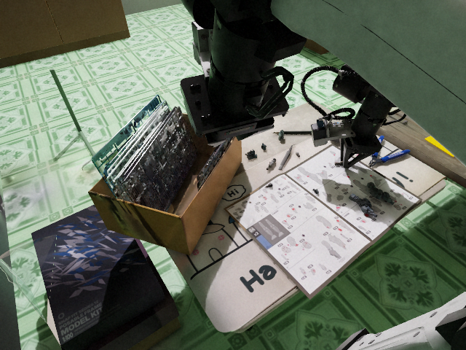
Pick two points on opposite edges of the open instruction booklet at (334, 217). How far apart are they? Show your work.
Real size ≈ 25.8 cm
Opposite edges: (290, 168), (365, 251)
Size in the image = √((365 - 290)² + (251 - 168)²) = 112 px
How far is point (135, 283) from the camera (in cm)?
64.3
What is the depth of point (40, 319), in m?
0.811
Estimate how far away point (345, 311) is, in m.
0.802
